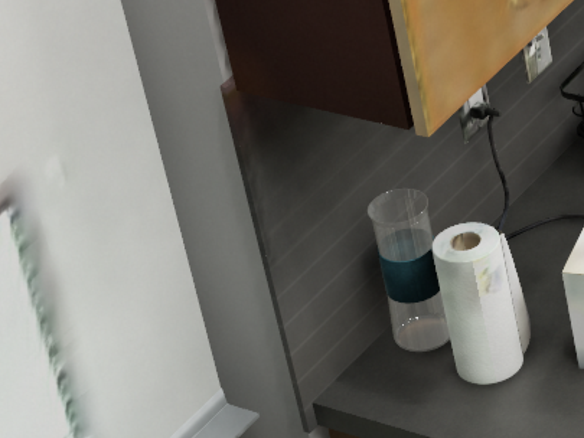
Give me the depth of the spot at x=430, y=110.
4.01 metres

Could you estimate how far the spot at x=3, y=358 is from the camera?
4.16 metres

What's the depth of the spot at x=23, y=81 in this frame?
4.08 metres

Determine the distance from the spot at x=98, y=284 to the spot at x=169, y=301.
0.16 metres

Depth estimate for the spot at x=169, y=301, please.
4.41 metres

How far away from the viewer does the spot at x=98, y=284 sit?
4.28 metres

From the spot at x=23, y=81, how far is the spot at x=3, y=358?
0.36 metres

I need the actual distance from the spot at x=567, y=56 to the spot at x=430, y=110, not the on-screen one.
0.85 metres

